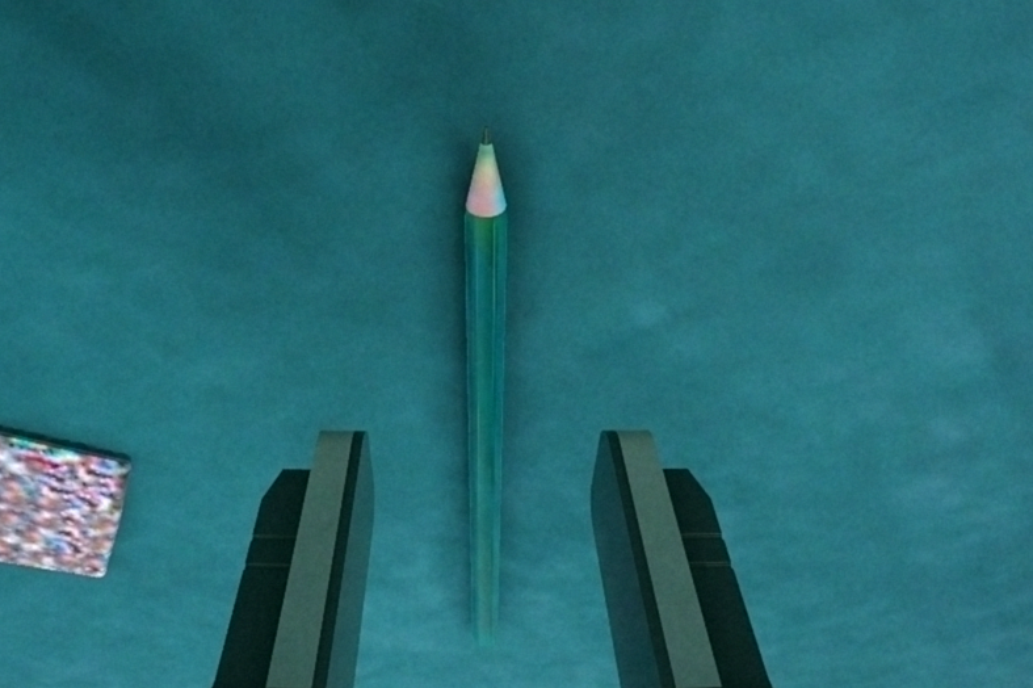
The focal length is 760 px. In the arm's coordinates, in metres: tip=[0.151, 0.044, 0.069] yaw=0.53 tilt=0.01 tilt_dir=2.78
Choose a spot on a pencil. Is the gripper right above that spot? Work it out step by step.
Pencil: at (491, 276)
Where the gripper would land: (480, 320)
Error right in the picture ≈ 0.002 m
Error up in the picture ≈ 0.011 m
Picture right, in the arm's axes = (cos(yaw), sin(yaw)) = (cos(0.53), sin(0.53)) = (0.863, 0.506)
Picture up, in the arm's axes = (-sin(yaw), cos(yaw)) = (-0.506, 0.863)
Move = error right × picture right + error up × picture up = 0.002 × (0.863, 0.506) + 0.011 × (-0.506, 0.863) = (-0.004, 0.011) m
Target = tip + move = (0.151, 0.044) + (-0.004, 0.011) = (0.147, 0.055) m
Distance to move = √((-0.004)² + 0.011²) = 0.012 m
Lined up (within 0.02 m)? 0.012 < 0.02, so yes
